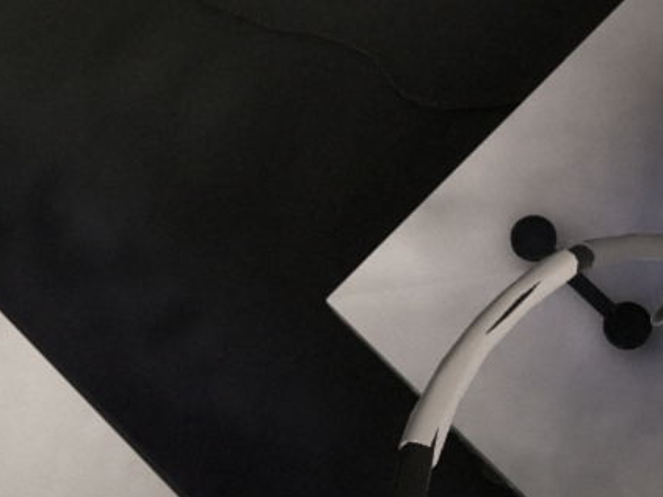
Query: Estimate the distance between the camera and the surface at (209, 177).
Result: 1.53 m
Query: Let me know the depth of the surface at (43, 82).
Result: 1.61 m
Query: What's the depth of the surface at (179, 320) in this frame?
Result: 1.48 m
